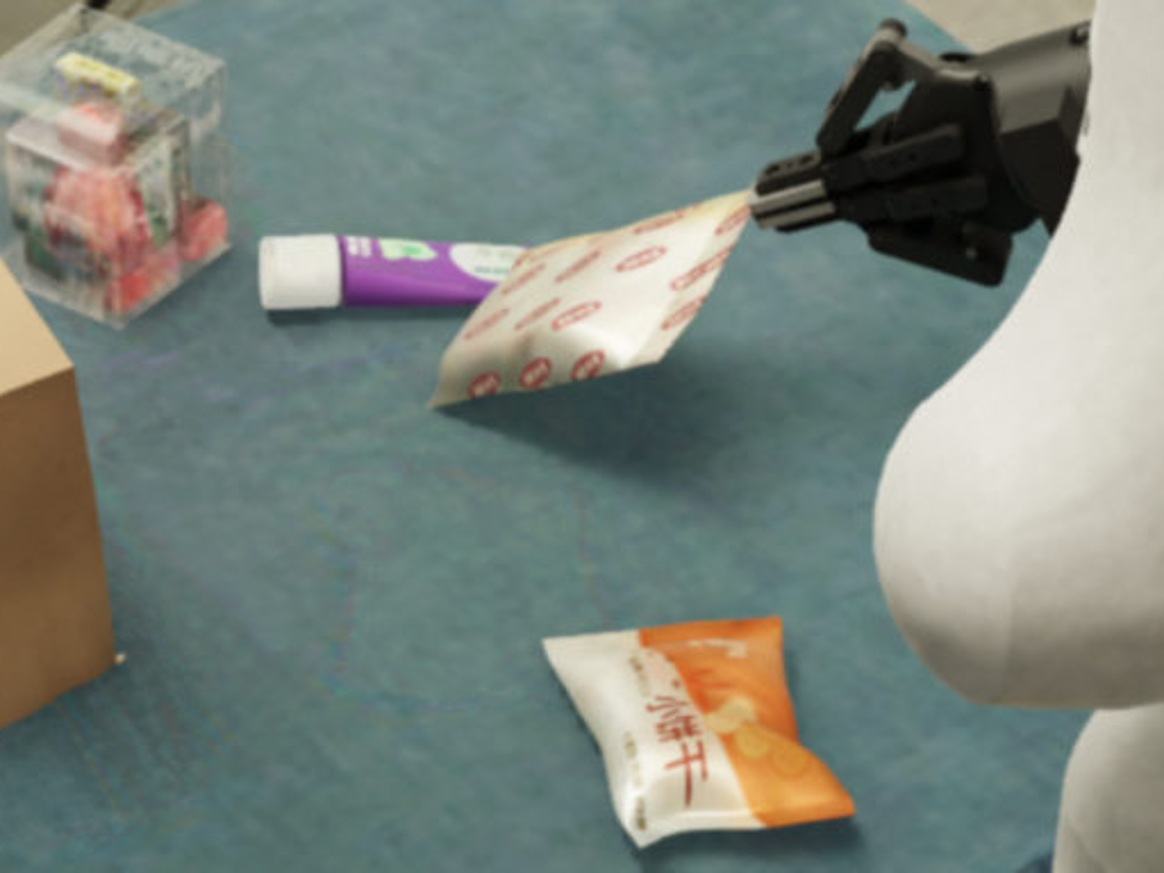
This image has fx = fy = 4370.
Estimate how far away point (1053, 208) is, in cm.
173.0
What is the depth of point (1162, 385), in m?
1.26
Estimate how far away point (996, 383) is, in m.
1.29
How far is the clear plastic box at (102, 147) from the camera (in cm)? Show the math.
Physical size ≈ 13.0 cm
Endpoints: (25, 38), (192, 273)
Size in the image = sqrt((192 - 25)^2 + (273 - 38)^2) = 288 px
Distance = focal length * physical size / size in the image = 4370 * 13.0 / 288 = 197.3 cm
